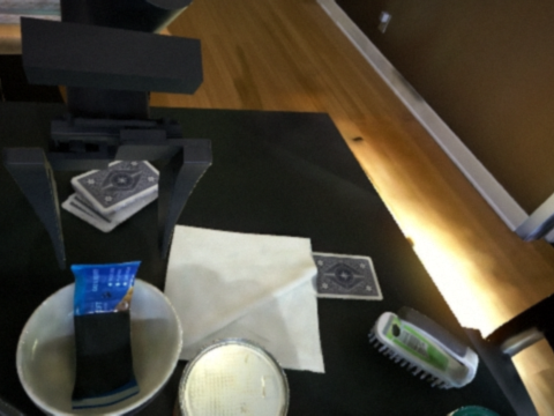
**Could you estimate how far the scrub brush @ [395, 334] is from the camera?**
about 43.0 centimetres

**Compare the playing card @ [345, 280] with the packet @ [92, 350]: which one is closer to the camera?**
the packet

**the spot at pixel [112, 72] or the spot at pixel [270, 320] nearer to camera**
the spot at pixel [112, 72]

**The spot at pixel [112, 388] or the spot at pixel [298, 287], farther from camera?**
the spot at pixel [298, 287]

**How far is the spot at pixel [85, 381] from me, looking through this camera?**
about 32.1 centimetres

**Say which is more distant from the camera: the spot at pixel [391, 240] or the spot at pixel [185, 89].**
the spot at pixel [391, 240]

